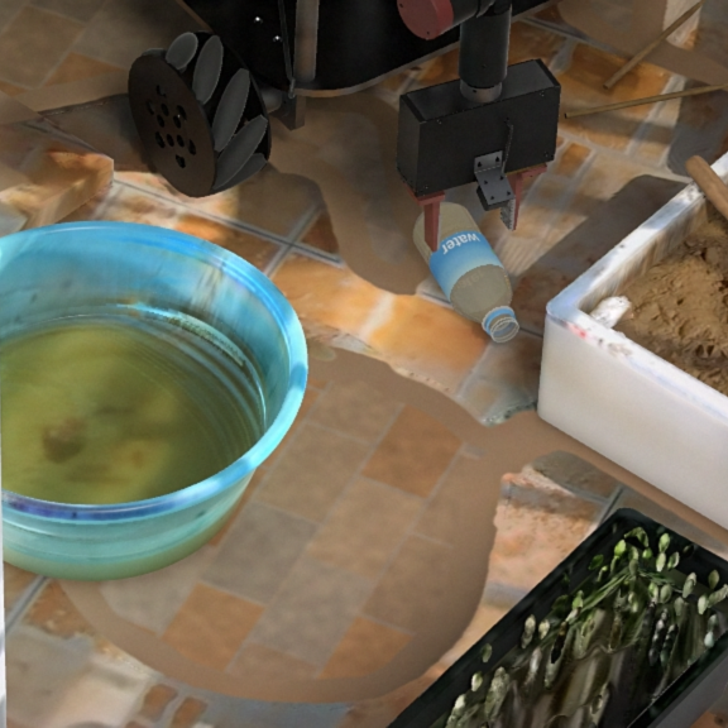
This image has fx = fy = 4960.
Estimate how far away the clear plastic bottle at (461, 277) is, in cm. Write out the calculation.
Physical size ≈ 5.8 cm
Edges: (442, 290), (496, 257)
Size in the image = √((496 − 442)² + (290 − 257)²) = 63 px
Depth = focal length × physical size / size in the image = 4960 × 5.8 / 63 = 456.6 cm
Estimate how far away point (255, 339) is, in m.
4.416
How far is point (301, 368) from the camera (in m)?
4.318
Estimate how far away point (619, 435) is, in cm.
440.1
